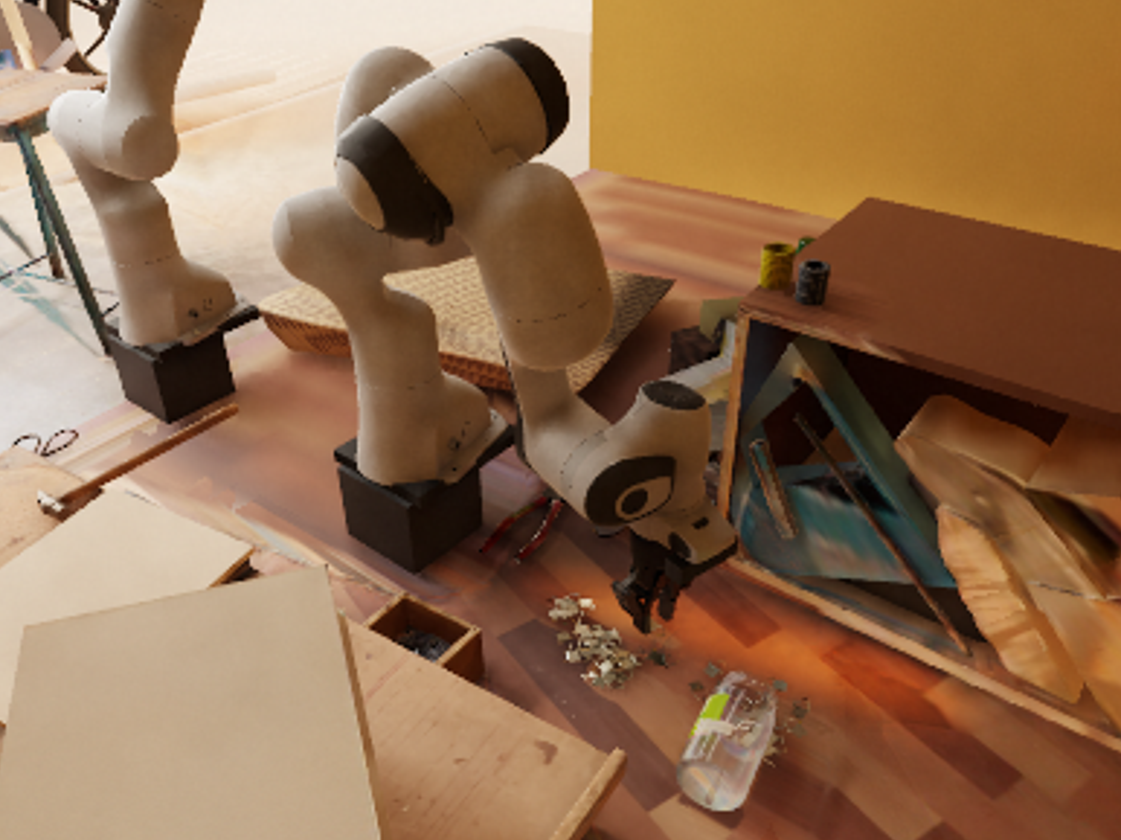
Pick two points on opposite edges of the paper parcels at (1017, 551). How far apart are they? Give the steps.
Actual size ≈ 36.4 cm
Opposite edges: (948, 395), (1080, 690)
Size in the image = √((1080 − 948)² + (690 − 395)²) = 323 px
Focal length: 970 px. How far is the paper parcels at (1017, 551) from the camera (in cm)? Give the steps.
Depth = focal length × actual size ÷ size in the image = 970 × 36.4 ÷ 323 = 109.3 cm
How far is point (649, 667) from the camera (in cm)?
119.5
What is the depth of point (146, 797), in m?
0.662
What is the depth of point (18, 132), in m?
1.883
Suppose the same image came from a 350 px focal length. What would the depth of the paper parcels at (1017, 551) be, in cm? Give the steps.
Depth = focal length × actual size ÷ size in the image = 350 × 36.4 ÷ 323 = 39.4 cm
